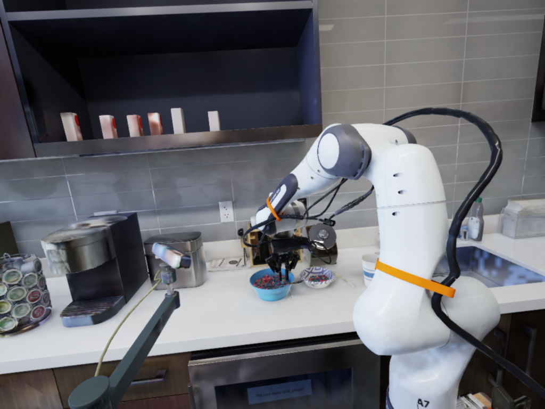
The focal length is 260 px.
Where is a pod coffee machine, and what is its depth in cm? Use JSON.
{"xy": [101, 241], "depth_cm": 92.6}
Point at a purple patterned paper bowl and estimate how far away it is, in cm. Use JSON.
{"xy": [311, 271], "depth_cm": 114.3}
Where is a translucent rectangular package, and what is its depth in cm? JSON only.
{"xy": [514, 228], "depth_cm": 136.7}
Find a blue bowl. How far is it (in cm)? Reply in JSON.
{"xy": [273, 297], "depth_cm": 96.3}
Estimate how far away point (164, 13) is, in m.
0.851
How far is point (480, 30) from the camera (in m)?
1.262
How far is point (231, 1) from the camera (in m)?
1.148
